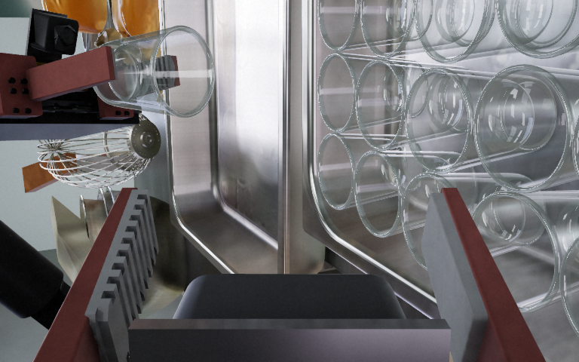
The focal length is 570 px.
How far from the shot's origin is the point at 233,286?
2.42 inches

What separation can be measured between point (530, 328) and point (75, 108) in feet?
1.032

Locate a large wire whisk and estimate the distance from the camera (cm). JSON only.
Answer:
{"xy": [145, 146], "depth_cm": 117.9}

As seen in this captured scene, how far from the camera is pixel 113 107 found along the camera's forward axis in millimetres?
412

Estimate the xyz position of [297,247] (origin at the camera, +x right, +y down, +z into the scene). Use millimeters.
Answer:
(7, 60, 516)

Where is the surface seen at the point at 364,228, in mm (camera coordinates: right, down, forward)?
(51, 32, 389)

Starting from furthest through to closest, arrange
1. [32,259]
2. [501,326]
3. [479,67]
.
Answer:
[32,259], [479,67], [501,326]

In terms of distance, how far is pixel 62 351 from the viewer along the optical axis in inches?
4.00

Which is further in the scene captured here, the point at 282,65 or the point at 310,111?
the point at 282,65

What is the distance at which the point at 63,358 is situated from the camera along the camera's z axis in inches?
3.96

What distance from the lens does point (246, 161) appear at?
2.244ft

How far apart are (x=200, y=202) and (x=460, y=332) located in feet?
2.209

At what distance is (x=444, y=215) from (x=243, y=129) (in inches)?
21.93

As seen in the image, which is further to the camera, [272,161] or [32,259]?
[272,161]

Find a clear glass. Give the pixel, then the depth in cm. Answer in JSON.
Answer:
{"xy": [165, 74], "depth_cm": 36.5}

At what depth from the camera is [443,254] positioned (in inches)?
5.11

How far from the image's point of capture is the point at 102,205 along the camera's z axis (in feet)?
3.721

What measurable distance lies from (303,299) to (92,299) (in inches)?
2.66

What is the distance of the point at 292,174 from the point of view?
0.493 m
